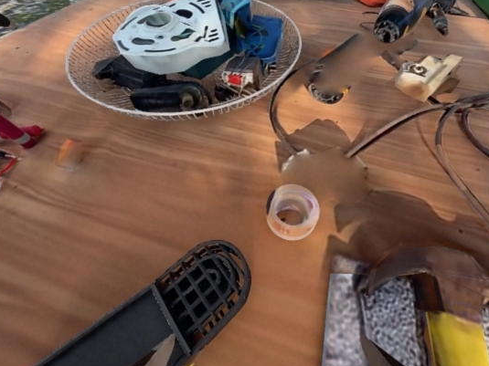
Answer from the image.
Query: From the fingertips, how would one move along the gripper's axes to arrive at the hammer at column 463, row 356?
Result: 12.2 centimetres to the right, 5.0 centimetres down and 5.4 centimetres forward
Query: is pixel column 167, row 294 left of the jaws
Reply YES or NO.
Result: YES
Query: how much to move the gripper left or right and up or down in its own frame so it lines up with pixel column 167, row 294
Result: 7.0 centimetres to the left and 2.0 centimetres down
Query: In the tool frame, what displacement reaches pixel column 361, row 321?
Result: 7.0 centimetres to the right, 4.6 centimetres down and 8.0 centimetres forward
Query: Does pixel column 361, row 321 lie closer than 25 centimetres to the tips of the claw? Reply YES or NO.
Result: YES
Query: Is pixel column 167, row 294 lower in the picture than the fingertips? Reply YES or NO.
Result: NO
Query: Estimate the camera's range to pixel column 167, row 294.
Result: ~14.9 centimetres
